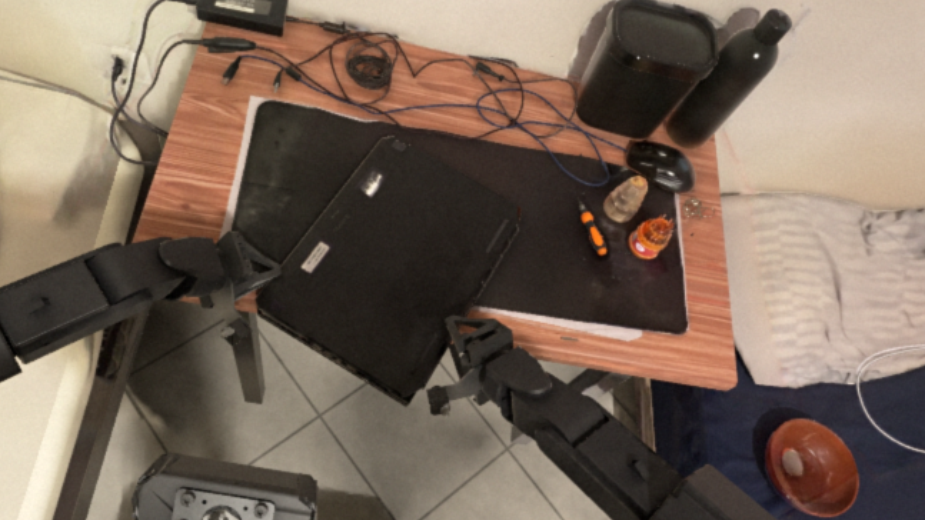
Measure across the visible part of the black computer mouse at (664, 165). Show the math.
True size ≈ 12.6 cm
Endpoints: (630, 148), (696, 181)
Size in pixels = √((696 - 630)² + (181 - 148)²) = 74 px
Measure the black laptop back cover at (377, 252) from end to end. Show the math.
True size ≈ 26.6 cm
Endpoints: (318, 217), (471, 308)
Size in pixels = √((471 - 318)² + (308 - 217)²) = 178 px
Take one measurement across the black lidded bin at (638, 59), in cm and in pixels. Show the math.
True size ≈ 16.5 cm
Endpoints: (596, 49), (691, 88)
Size in pixels = √((691 - 596)² + (88 - 49)²) = 103 px
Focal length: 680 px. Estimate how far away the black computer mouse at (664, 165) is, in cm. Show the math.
Distance = focal length × true size / size in pixels = 680 × 12.6 / 74 = 115.8 cm
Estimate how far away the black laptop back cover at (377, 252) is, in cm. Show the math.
Distance = focal length × true size / size in pixels = 680 × 26.6 / 178 = 101.6 cm
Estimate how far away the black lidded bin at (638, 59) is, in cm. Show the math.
Distance = focal length × true size / size in pixels = 680 × 16.5 / 103 = 108.9 cm
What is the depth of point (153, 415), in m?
1.679
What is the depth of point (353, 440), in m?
1.739
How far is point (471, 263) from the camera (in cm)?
103.2
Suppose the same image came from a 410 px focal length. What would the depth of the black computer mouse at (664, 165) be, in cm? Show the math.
Distance = focal length × true size / size in pixels = 410 × 12.6 / 74 = 69.8 cm
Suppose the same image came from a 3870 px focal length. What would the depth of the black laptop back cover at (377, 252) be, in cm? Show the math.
Distance = focal length × true size / size in pixels = 3870 × 26.6 / 178 = 578.3 cm
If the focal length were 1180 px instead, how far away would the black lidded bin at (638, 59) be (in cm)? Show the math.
Distance = focal length × true size / size in pixels = 1180 × 16.5 / 103 = 189.0 cm
